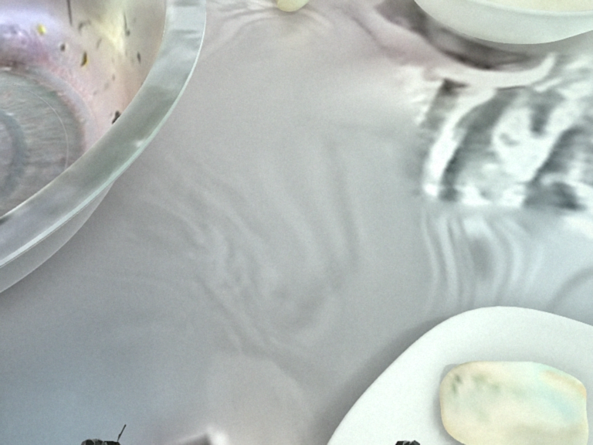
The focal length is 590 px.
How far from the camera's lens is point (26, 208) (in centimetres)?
16.6

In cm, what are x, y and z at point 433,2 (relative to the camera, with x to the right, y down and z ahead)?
(7.7, -12.4, 33.0)

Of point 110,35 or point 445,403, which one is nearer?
point 445,403

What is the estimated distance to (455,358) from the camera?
218 millimetres

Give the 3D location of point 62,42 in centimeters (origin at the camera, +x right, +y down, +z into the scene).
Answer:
(-12.9, -9.9, 32.3)

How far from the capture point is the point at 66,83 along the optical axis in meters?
0.319

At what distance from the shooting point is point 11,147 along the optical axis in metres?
0.290

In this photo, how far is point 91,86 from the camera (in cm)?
31.2

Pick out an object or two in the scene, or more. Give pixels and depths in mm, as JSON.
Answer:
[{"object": "white flour bowl", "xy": [494, 18], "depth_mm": 314}]

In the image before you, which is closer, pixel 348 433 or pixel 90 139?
pixel 348 433

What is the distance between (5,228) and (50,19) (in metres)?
0.204

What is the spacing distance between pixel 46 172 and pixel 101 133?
0.033m

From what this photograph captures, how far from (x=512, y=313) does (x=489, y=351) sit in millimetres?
18

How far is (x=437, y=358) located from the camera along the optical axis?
217 millimetres

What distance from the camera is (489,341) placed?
0.730ft

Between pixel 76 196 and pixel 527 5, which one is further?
pixel 527 5

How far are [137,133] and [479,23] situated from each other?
0.726 feet

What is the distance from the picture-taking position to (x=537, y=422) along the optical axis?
0.605ft
